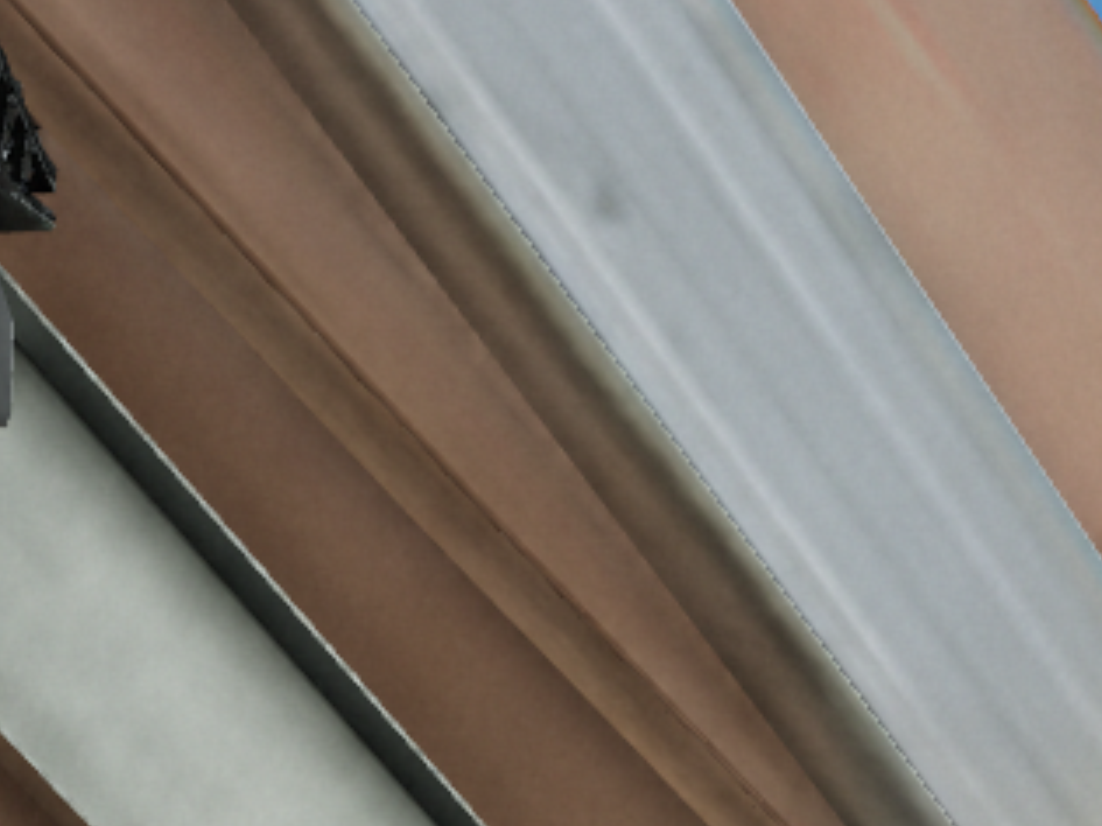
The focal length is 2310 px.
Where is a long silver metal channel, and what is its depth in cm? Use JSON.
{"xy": [781, 523], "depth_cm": 28.7}
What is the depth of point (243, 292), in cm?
27.8
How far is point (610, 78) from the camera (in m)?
0.279
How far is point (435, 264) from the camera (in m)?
0.282
